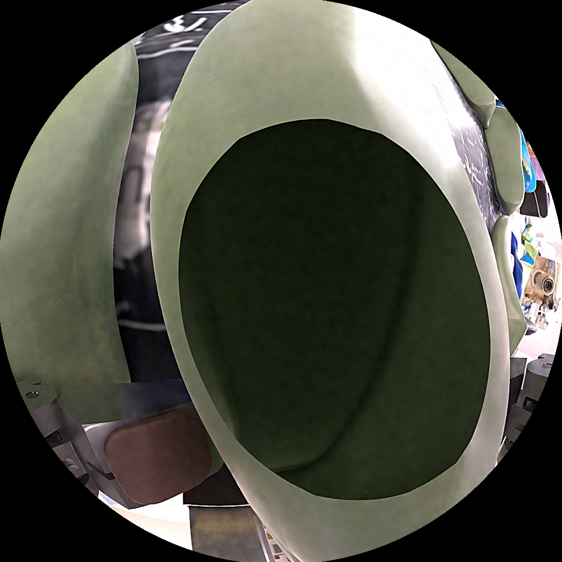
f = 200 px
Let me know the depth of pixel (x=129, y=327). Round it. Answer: 3 inches
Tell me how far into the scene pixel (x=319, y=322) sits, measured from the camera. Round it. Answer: 3 inches
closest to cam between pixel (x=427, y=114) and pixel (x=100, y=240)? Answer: pixel (x=427, y=114)
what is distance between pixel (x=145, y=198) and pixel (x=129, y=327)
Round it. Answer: 3 inches
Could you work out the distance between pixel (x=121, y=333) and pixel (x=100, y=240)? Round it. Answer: 2 inches
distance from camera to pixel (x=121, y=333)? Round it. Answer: 3 inches
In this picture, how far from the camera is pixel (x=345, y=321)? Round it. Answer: 3 inches
